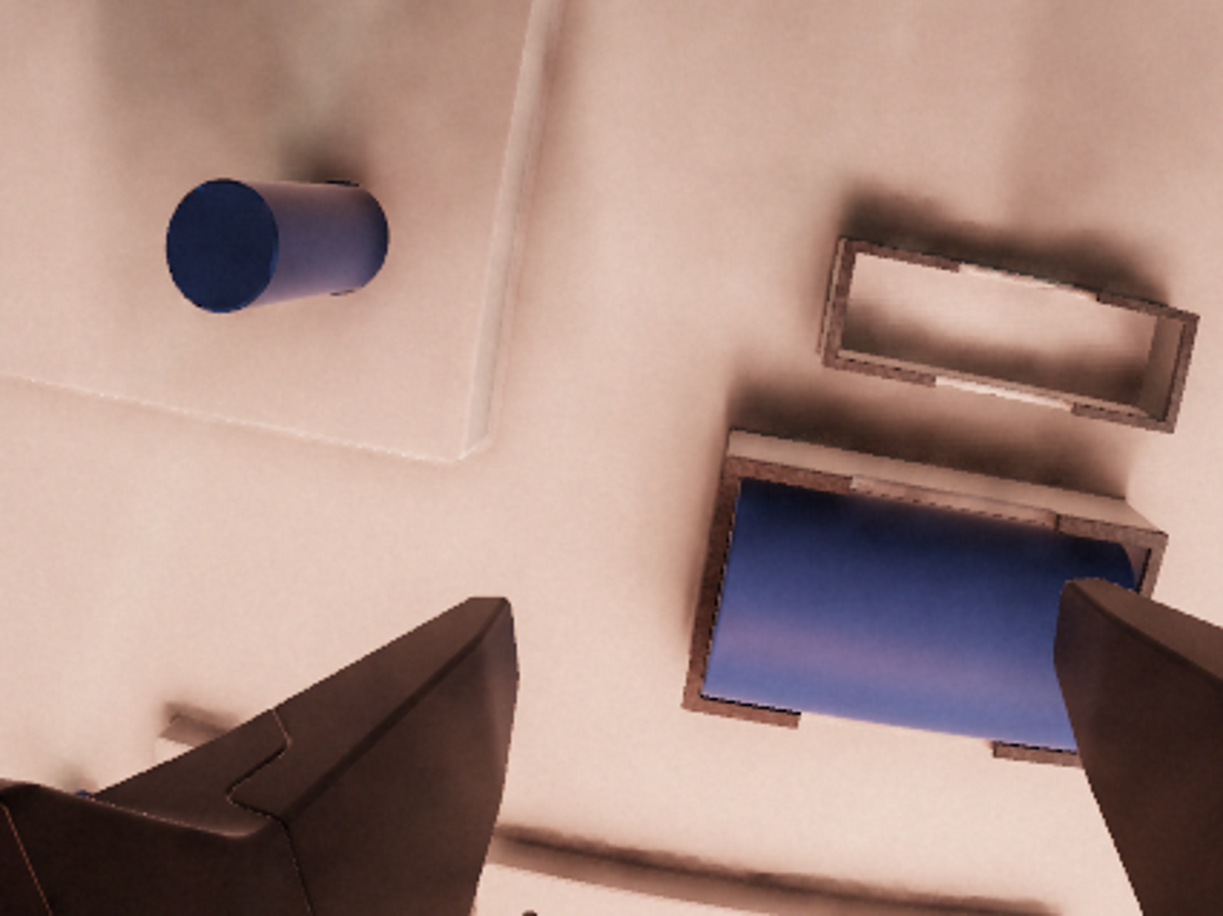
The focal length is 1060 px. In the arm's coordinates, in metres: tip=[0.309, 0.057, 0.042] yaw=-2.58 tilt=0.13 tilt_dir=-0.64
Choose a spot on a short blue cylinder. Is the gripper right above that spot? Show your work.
Short blue cylinder: at (317, 234)
Spot straight below the gripper: (785, 557)
Gap right in the picture ≈ -0.058 m
Gap up in the picture ≈ 0.045 m
Picture right, in the arm's axes = (cos(yaw), sin(yaw)) = (cos(-2.58), sin(-2.58)) = (-0.846, -0.533)
Picture up, in the arm's axes = (-sin(yaw), cos(yaw)) = (0.533, -0.846)
Move = gap right * picture right + gap up * picture up = -0.058 * (-0.846, -0.533) + 0.045 * (0.533, -0.846) = (0.073, -0.007) m
Target = tip + move = (0.309, 0.057) + (0.073, -0.007) = (0.382, 0.050) m
Distance to move = sqrt(0.073^2 + (-0.007)^2) = 0.073 m
Lined up (within 0.02 m)? 0.073 >= 0.02, so no
